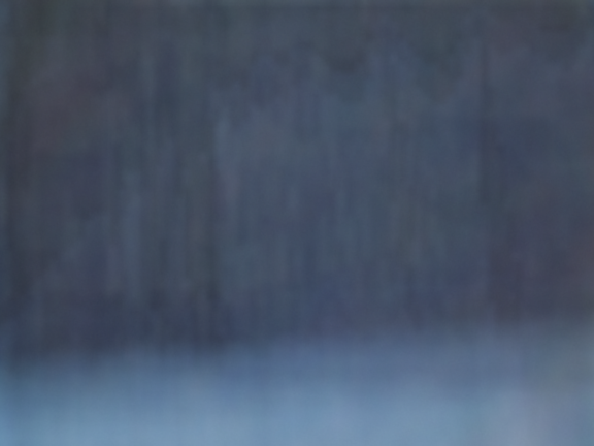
Taking depth into account, what's the distance between the surface at (6, 132) and the surface at (250, 428)? Answer: 42 mm.
camera to the surface at (60, 280) distance pls Answer: 88 mm.
What's the depth to the surface at (301, 104)? Answer: 89 mm.
Depth reading at the surface at (520, 60)? Answer: 90 mm.
